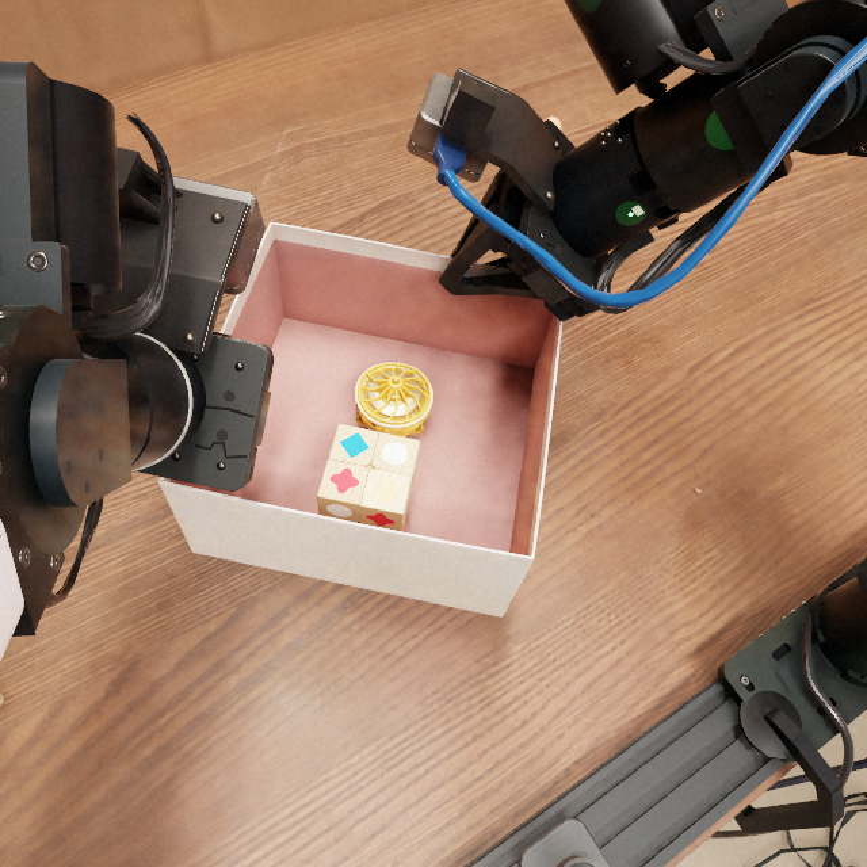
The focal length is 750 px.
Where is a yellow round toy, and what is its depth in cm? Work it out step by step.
Position in the image: (389, 392)
Opposite edges: (355, 390), (431, 406)
Size in the image = sqrt((431 - 355)^2 + (406 - 390)^2) = 78 px
True size: about 5.1 cm
Depth = focal length * true size / size in the image = 750 * 5.1 / 78 = 49.0 cm
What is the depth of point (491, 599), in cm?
41.9
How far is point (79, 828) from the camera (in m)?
0.421
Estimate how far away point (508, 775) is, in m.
0.459
